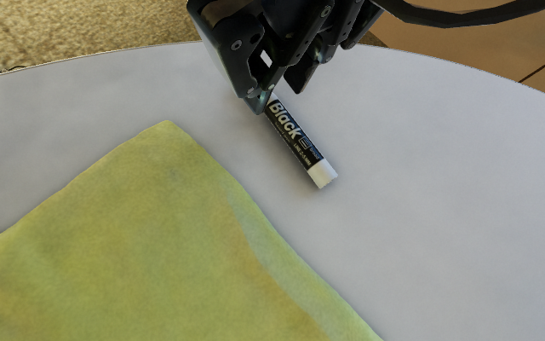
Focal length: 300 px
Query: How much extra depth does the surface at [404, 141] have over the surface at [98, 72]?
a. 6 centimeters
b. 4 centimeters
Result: b. 4 centimeters
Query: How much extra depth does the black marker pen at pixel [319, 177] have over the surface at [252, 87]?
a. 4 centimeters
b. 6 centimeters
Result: b. 6 centimeters
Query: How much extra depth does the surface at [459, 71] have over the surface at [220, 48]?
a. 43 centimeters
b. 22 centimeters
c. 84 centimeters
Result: b. 22 centimeters
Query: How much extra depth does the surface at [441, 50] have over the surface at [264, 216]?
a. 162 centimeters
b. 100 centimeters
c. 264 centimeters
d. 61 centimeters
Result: b. 100 centimeters
